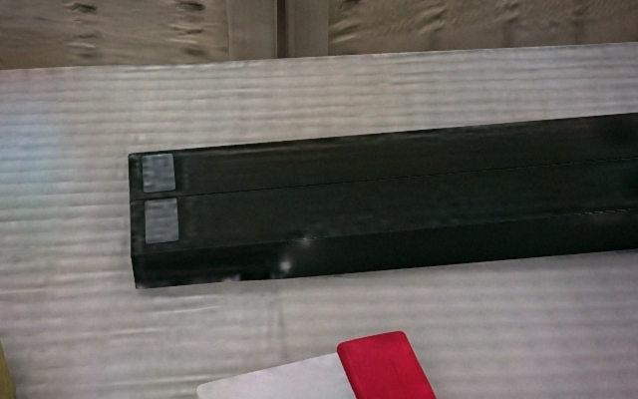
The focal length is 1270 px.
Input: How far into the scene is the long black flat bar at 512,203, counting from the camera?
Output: 445 mm
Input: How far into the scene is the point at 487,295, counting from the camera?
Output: 434 mm
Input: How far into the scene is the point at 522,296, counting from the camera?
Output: 433 mm
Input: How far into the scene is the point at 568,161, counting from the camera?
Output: 465 mm
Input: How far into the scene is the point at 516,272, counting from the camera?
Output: 444 mm
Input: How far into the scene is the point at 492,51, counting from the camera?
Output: 570 mm
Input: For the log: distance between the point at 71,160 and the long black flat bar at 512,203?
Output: 174 mm
